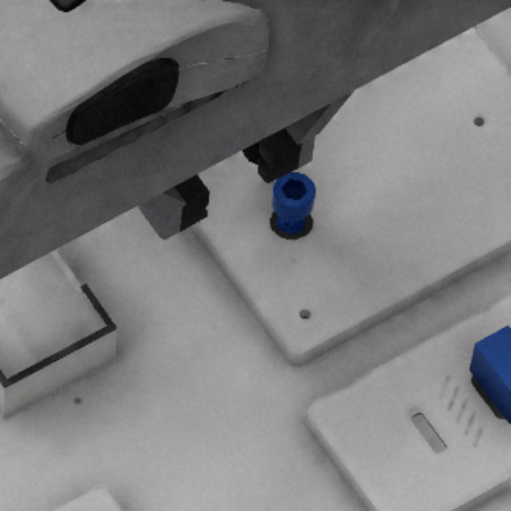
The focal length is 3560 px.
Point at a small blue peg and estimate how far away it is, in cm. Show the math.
Position in the image: (295, 191)
Opposite edges: (271, 203), (314, 203)
Size in the image = 314 - 271 = 43 px
True size ≈ 1.3 cm
Distance from the camera = focal length * true size / size in the image = 3560 * 1.3 / 43 = 107.6 cm
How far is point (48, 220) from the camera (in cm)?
95.1
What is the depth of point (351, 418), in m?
1.04
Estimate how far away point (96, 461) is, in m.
1.04
